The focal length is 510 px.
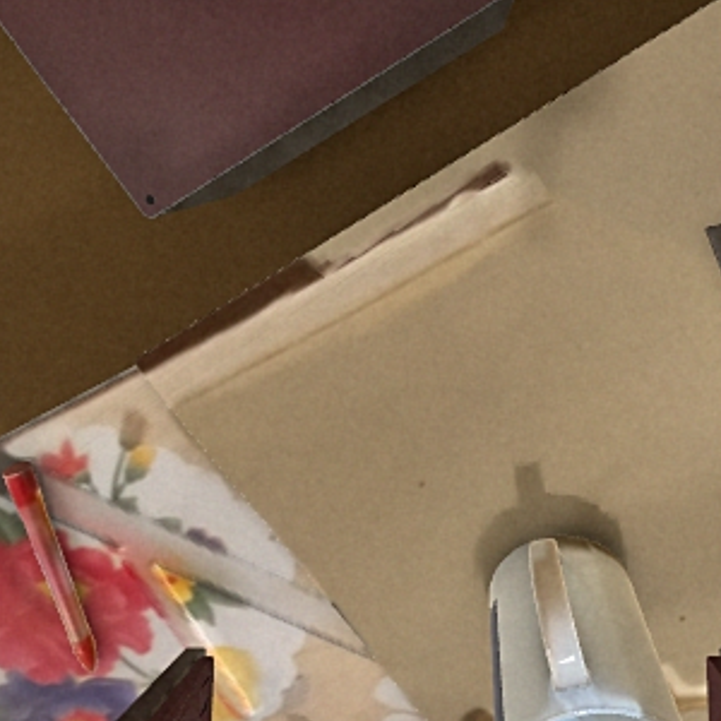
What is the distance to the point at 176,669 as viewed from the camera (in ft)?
0.33

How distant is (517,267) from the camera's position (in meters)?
0.23

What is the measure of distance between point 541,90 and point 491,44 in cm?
12.1

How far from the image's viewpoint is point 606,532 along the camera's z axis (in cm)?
27.9

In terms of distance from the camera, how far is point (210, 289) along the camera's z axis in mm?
1129

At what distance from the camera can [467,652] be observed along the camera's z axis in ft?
1.10

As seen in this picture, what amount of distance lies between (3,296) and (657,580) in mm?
1319

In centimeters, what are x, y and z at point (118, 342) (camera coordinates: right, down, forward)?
(-46.7, -6.2, 122.8)

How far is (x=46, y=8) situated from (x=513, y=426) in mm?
760

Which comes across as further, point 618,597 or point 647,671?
point 618,597

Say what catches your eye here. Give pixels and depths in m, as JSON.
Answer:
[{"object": "red pen", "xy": [63, 587], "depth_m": 0.361}, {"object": "mug", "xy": [585, 618], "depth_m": 0.235}]

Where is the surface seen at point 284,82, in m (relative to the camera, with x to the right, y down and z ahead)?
(-0.078, -0.357, 0.630)

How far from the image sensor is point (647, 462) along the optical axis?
0.26 m

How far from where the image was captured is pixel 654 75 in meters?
0.18

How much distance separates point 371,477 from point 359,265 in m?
0.12

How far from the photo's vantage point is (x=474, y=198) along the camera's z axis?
0.22 metres

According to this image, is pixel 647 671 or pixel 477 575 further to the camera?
pixel 477 575
